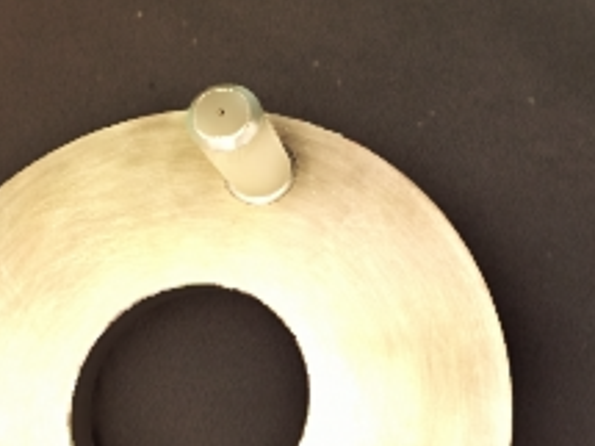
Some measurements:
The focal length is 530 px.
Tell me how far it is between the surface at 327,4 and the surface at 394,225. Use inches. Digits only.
2.7
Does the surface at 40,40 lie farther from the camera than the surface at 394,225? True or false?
True
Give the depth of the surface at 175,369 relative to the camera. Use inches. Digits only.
5.1
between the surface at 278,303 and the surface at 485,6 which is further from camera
surface at 485,6
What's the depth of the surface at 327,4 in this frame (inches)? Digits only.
6.0
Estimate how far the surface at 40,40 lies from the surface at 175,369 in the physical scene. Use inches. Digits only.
3.8
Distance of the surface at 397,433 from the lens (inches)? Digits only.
4.1
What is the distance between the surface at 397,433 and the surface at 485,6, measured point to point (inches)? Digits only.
4.5
